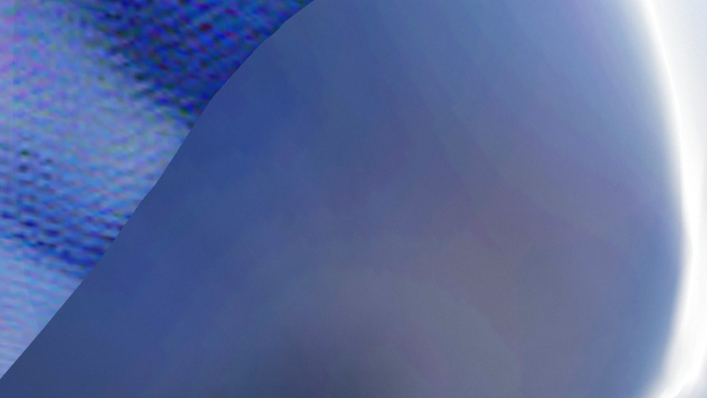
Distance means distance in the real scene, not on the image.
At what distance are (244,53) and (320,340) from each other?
0.096 m

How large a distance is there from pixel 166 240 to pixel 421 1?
0.337 ft

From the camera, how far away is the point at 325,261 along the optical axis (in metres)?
0.208

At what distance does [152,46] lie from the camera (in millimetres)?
236

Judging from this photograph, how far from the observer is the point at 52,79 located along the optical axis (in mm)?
237

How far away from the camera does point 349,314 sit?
20.8 centimetres

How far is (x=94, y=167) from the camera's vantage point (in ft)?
0.785

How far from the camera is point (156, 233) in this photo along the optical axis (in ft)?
0.691

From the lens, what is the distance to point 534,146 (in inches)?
8.23

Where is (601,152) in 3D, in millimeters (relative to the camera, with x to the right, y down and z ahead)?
(74, -14, 212)

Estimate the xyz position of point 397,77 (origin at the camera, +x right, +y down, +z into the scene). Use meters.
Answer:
(0.013, -0.036, 0.208)

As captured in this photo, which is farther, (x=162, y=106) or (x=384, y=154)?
(x=162, y=106)

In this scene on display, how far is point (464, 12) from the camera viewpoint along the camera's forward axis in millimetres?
208

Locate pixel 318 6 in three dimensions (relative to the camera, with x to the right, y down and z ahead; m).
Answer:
(-0.010, -0.056, 0.207)

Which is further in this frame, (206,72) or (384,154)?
(206,72)

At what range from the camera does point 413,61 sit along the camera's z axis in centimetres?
20.7

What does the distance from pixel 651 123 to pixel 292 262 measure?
118 mm

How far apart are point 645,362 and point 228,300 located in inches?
5.21

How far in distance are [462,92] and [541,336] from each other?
7.7cm

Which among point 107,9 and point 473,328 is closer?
point 473,328

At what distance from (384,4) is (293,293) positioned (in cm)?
8.8
